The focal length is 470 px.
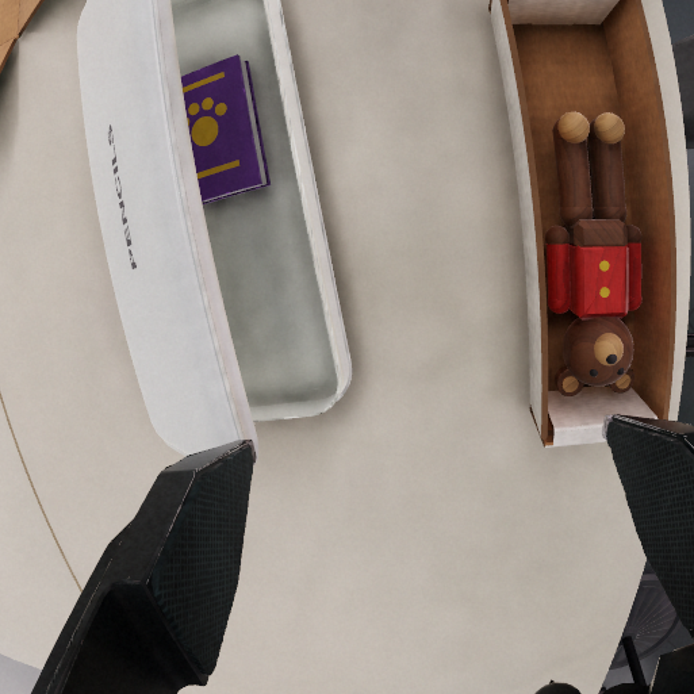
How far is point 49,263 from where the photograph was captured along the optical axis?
0.228 m

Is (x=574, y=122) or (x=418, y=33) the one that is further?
(x=418, y=33)

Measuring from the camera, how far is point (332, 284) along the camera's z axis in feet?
0.625

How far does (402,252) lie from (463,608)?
20.1cm

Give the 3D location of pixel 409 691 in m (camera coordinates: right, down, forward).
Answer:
(0.043, 0.244, 0.272)

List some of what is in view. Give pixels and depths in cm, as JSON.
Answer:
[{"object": "white box", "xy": [210, 284], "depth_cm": 13.0}, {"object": "bear", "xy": [595, 263], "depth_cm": 15.6}]

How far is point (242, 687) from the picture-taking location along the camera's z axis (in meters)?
0.305

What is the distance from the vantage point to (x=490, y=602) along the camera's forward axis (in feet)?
0.775

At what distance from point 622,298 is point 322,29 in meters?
0.165

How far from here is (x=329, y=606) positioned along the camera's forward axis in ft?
0.845

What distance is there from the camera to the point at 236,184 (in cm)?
18.0

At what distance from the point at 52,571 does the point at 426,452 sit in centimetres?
32.8

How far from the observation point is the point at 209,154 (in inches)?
7.07

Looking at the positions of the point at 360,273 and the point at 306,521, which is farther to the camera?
the point at 306,521

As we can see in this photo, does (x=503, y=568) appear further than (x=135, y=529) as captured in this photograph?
Yes

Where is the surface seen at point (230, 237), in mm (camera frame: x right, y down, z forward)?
(-51, -48, 200)

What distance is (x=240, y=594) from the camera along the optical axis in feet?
0.881

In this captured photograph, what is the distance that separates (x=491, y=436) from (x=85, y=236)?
8.93 inches
